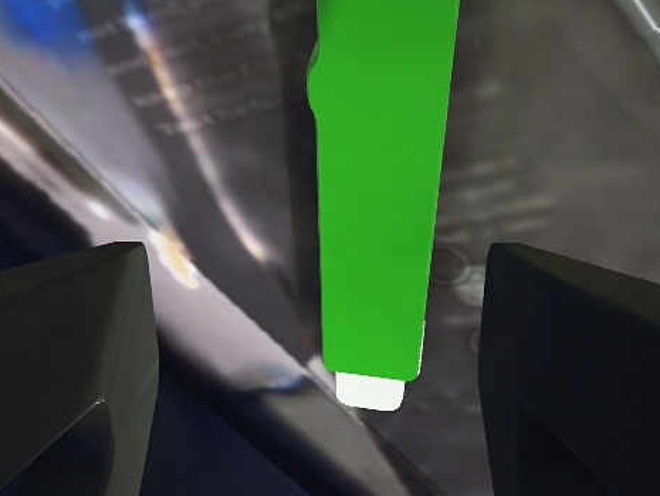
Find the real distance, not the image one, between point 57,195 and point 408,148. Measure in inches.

2.4

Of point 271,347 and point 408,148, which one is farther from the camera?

point 271,347

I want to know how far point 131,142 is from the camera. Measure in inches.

4.6

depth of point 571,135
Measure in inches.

4.2

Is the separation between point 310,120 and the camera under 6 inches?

yes

